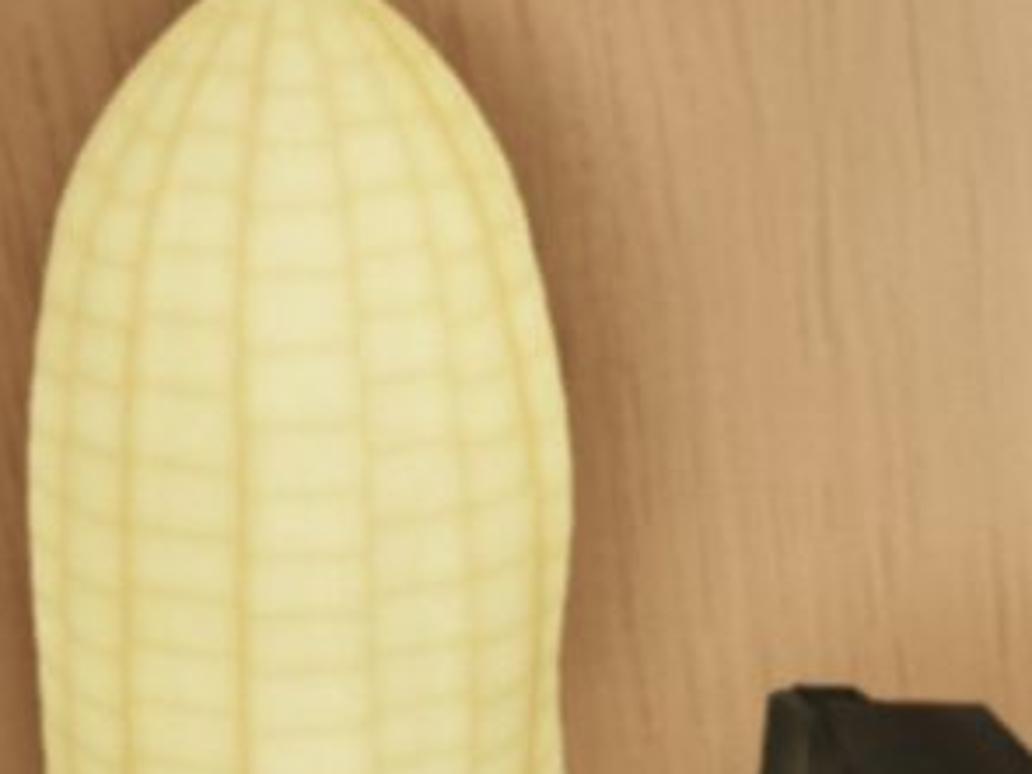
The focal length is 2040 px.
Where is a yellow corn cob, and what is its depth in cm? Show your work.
Pixel: (194, 404)
Opposite edges: (32, 551), (570, 551)
Apparent span = 570 − 32 = 538 px
Actual span ≈ 3.0 cm
Depth = focal length × actual span / apparent span = 2040 × 3.0 / 538 = 11.4 cm
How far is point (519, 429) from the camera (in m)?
0.112
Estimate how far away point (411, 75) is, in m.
0.111
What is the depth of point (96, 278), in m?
0.110
